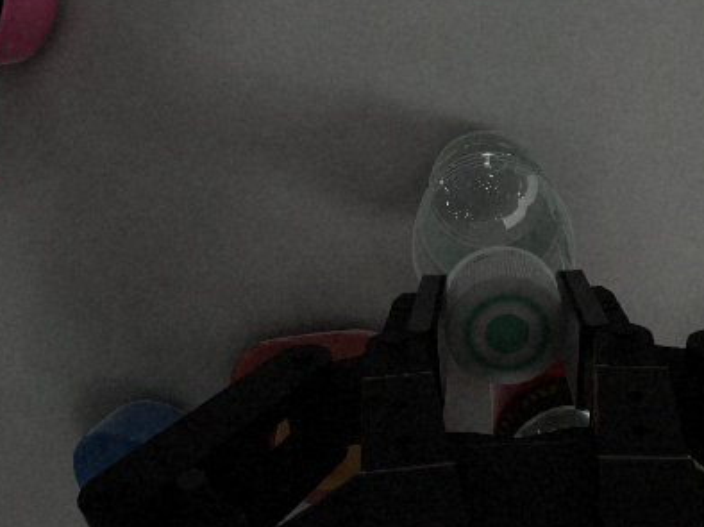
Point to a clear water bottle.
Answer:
(474,204)

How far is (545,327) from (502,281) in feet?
0.05

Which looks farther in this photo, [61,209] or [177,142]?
[61,209]

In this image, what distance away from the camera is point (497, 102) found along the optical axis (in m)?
0.29

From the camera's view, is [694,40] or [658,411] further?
[694,40]

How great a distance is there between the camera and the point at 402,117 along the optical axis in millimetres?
306

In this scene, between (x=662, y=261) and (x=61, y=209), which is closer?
(x=662, y=261)

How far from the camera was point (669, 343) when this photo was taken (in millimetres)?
319

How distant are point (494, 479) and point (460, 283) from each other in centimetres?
7.0

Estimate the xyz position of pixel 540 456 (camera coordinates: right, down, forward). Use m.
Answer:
(0.026, 0.029, 0.077)

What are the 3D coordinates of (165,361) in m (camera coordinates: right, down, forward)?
(-0.136, 0.070, 0.394)

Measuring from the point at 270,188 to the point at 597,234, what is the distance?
0.19 meters

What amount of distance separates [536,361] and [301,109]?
0.23m

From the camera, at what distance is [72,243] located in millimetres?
378

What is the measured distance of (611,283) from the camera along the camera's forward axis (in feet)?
1.03

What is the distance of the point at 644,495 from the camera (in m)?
0.05

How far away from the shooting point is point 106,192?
0.36 metres

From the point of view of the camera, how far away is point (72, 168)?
35.9 centimetres
